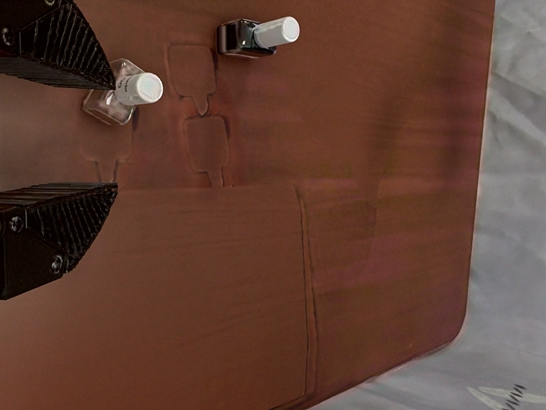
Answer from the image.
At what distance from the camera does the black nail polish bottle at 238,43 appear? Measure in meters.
0.318m.
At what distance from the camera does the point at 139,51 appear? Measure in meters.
0.306m.
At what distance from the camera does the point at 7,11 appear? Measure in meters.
0.118m.
